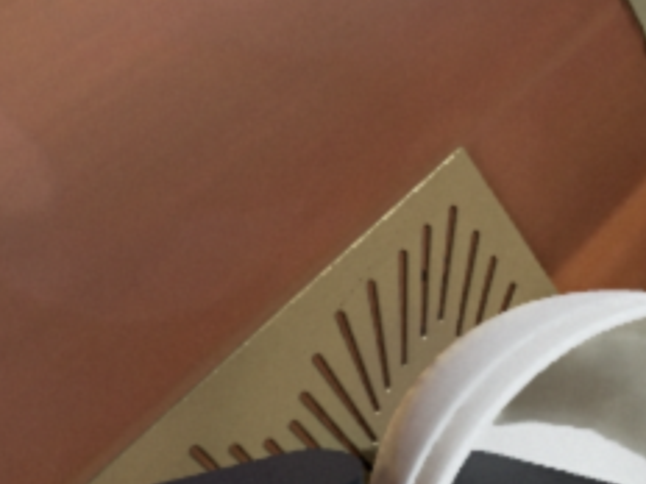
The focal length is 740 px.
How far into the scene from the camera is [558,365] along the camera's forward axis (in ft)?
0.650

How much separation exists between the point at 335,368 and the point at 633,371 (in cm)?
12.1

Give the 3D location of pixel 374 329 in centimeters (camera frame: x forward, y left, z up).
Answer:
(29.3, -2.1, -3.4)

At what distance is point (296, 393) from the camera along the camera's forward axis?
283 millimetres

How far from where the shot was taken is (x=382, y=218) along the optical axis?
28.7 cm

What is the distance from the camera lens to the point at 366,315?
0.290 m

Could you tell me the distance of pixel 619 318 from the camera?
14.0 centimetres

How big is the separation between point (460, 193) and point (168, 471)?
0.148 metres

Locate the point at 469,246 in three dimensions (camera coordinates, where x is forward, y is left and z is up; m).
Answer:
(0.304, -0.061, -0.002)

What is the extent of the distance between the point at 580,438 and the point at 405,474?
0.271ft

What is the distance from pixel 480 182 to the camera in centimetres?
30.1

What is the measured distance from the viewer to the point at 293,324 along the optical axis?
0.279m

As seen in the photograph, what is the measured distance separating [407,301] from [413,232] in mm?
28

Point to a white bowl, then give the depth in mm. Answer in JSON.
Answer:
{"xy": [419, 435], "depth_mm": 151}

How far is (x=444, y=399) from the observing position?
15.1 centimetres
